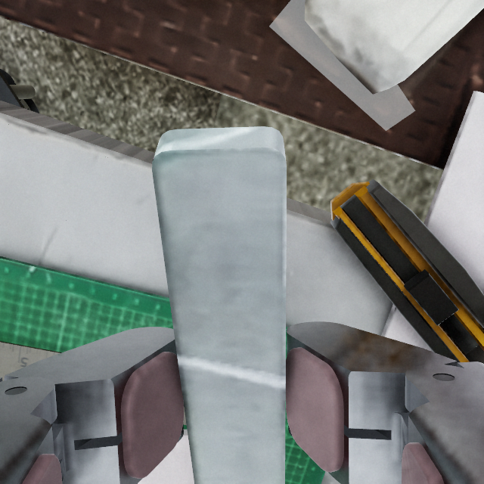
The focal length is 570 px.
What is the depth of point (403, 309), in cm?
24.6
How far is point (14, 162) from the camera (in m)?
0.25
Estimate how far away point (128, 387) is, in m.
0.15
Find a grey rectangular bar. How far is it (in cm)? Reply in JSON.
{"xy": [198, 177], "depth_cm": 13.1}
